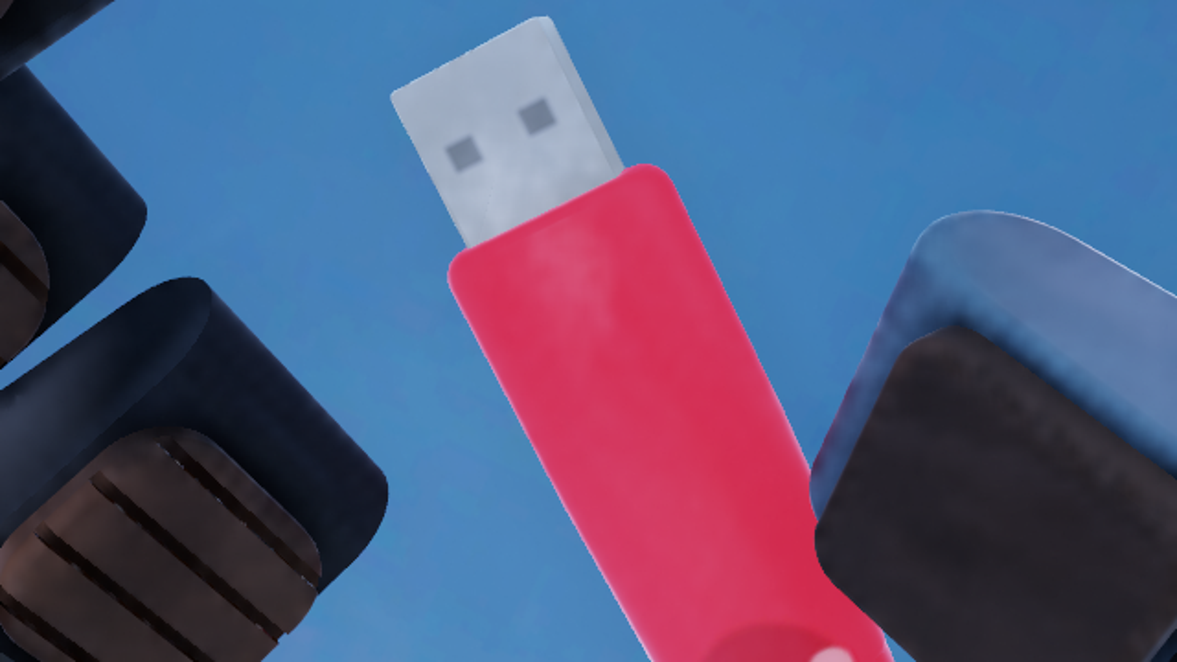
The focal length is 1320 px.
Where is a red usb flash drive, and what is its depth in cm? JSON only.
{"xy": [738, 521], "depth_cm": 9.2}
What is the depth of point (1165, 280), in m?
0.092
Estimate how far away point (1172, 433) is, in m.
0.064
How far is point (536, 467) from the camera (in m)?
0.104
